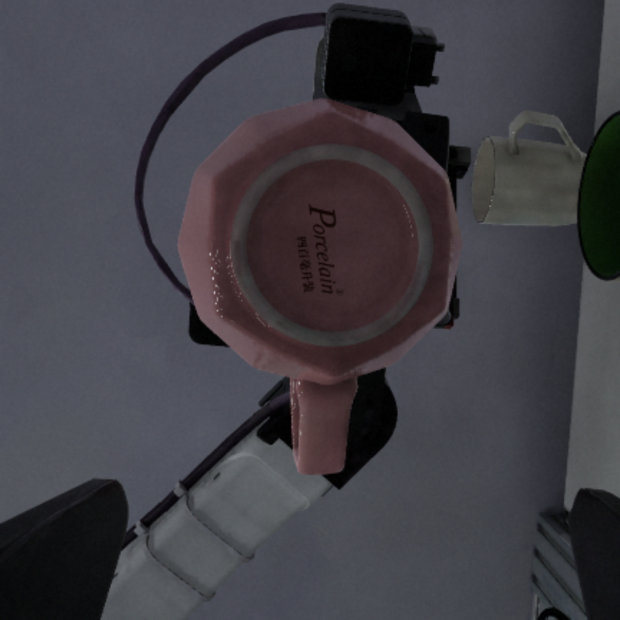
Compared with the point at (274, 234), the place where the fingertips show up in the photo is lower.
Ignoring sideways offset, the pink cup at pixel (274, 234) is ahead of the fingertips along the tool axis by 6 centimeters.
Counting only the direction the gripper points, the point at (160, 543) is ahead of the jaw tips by 15 centimeters.
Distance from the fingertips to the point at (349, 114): 9 centimeters.
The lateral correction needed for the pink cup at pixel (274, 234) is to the left.
